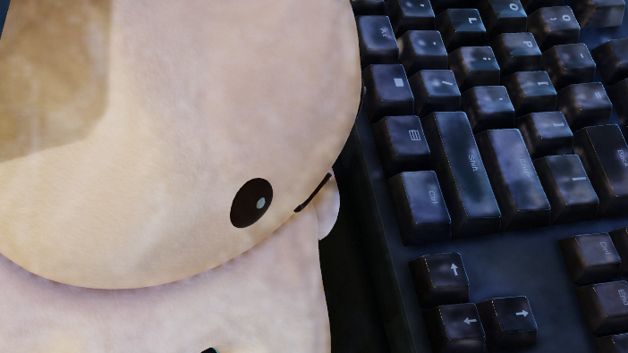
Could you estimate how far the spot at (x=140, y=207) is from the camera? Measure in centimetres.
21.6
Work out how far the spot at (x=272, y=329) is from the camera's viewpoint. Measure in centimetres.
27.1
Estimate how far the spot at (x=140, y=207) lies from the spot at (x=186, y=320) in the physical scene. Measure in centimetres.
5.0
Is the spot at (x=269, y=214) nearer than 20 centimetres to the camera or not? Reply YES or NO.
NO
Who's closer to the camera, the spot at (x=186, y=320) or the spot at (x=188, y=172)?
spot at (x=188, y=172)
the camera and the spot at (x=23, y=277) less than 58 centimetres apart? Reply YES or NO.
YES
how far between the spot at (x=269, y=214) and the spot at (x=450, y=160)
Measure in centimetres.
15.8
